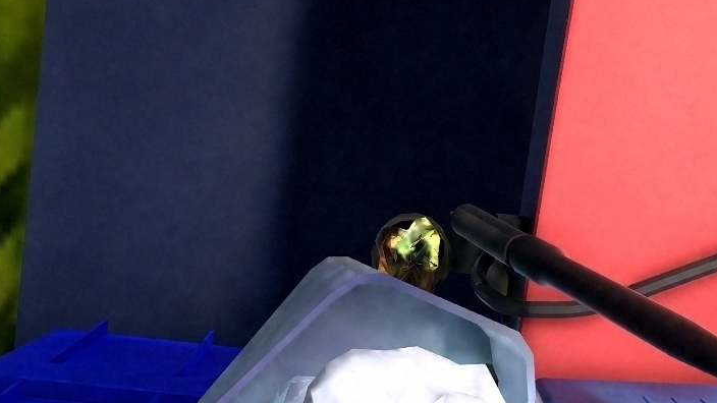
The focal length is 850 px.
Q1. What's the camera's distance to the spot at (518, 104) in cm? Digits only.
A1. 100.7

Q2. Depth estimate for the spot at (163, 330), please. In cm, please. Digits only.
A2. 105.7

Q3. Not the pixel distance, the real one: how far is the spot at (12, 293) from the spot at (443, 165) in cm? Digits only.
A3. 55.1

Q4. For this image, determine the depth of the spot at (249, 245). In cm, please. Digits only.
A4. 104.1

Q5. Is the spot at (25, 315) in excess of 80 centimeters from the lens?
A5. Yep

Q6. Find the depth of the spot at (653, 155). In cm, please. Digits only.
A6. 27.8

